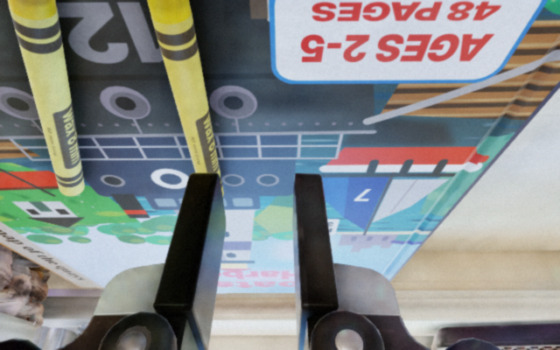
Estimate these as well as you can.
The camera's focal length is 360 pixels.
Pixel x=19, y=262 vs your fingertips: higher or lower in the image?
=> Lower.
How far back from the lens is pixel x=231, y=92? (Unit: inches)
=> Around 3.9 inches.
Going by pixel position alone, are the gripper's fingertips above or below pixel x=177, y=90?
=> Below.
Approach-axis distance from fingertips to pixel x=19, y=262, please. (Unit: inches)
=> Around 3.3 inches.
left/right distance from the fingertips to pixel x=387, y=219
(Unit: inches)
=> Right 2.2 inches.
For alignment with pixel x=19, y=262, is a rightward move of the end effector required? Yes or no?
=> No.
